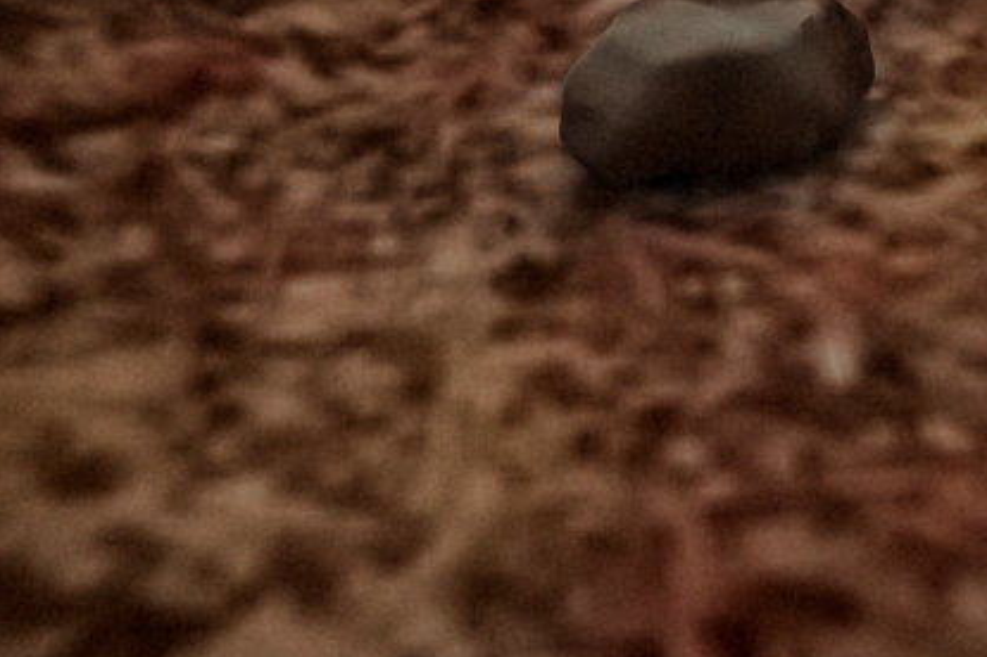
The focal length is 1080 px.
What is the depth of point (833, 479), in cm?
11.1
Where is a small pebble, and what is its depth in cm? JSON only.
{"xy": [700, 96], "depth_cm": 13.3}
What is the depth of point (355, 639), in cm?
9.9
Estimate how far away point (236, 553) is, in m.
0.11
